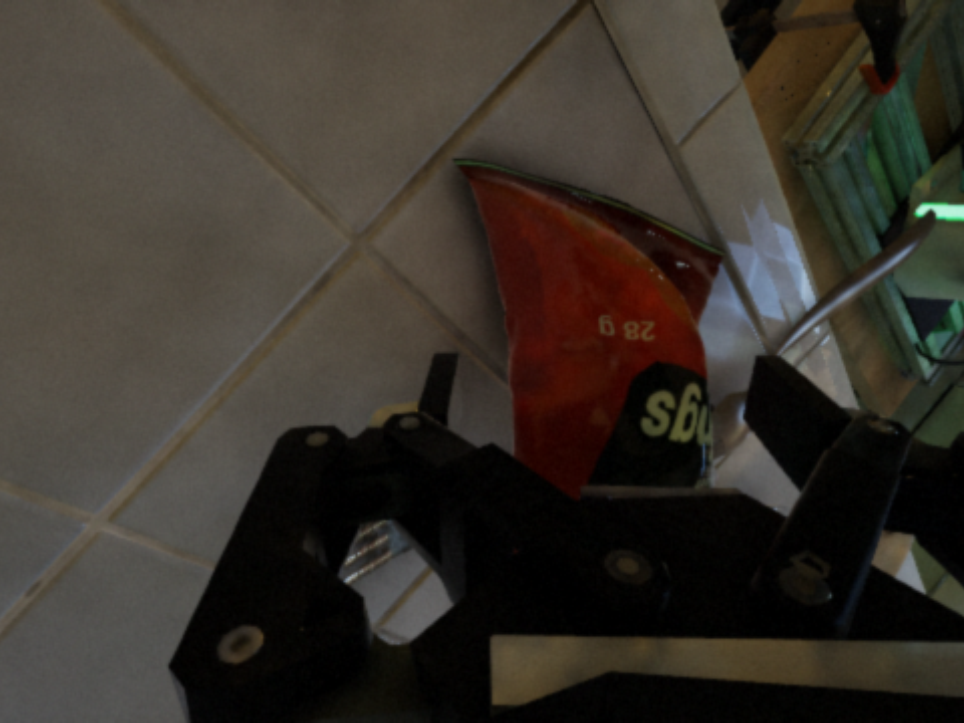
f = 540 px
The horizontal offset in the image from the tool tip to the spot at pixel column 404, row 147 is 59 mm to the left.
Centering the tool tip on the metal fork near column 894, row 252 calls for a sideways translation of 173 mm to the right.
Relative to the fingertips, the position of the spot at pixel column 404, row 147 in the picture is higher.
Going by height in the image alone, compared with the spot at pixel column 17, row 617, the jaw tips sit higher.
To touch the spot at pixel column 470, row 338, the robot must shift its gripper 41 mm to the left, 1 mm up and 21 mm forward.
